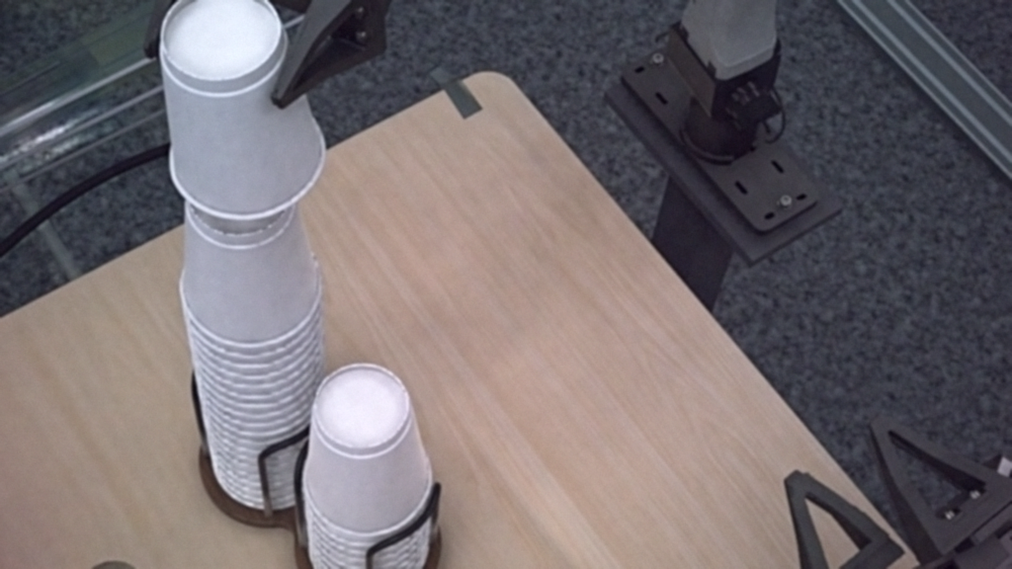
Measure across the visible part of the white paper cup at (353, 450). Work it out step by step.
Actual span ≈ 8.1 cm
Opposite edges: (308, 450), (425, 450)
Span in the image = 425 - 308 = 117 px
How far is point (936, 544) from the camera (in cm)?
84.0
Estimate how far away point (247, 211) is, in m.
0.90
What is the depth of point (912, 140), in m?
2.39
